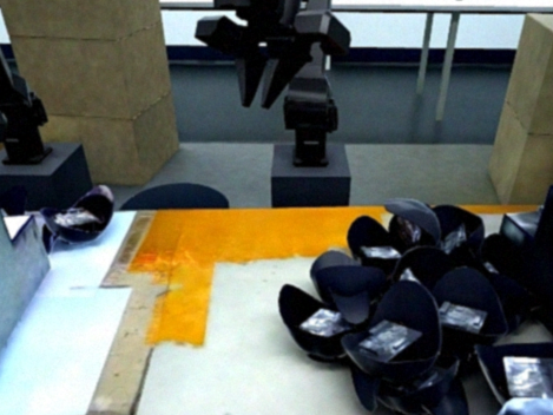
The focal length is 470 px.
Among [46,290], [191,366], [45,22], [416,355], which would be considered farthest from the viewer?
[45,22]

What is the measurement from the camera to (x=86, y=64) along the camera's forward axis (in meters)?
2.14

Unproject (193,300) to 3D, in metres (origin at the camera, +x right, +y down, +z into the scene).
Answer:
(-0.094, 0.107, 0.547)

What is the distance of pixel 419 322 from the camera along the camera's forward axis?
16.52 inches

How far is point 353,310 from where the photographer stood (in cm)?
44.3

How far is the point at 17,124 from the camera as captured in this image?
2.786 ft

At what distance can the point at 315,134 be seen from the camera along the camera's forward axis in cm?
81.9

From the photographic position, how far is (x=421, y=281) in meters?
0.52

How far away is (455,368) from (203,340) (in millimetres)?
251

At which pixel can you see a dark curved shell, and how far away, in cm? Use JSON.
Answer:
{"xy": [93, 199], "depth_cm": 67.9}

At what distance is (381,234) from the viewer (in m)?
0.60

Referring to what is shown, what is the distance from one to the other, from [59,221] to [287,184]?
0.36m

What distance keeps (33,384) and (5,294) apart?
10.2cm

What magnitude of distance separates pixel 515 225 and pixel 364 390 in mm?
274

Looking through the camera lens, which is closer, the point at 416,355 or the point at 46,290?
the point at 416,355

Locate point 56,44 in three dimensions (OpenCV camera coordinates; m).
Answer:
(-0.955, -0.709, 2.123)

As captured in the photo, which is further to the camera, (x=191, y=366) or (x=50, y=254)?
(x=50, y=254)

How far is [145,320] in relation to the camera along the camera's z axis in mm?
521
